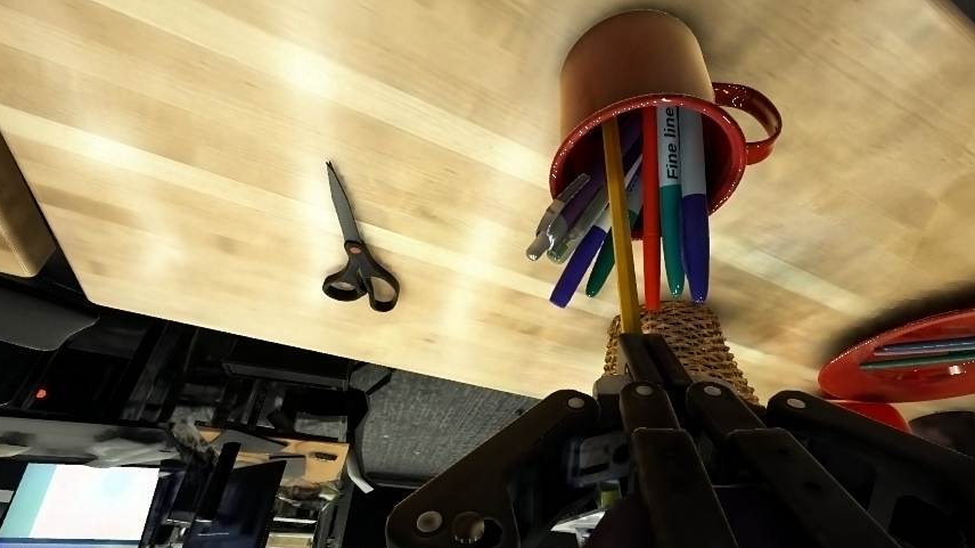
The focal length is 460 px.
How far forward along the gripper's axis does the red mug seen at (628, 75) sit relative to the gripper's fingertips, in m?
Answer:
About 0.07 m
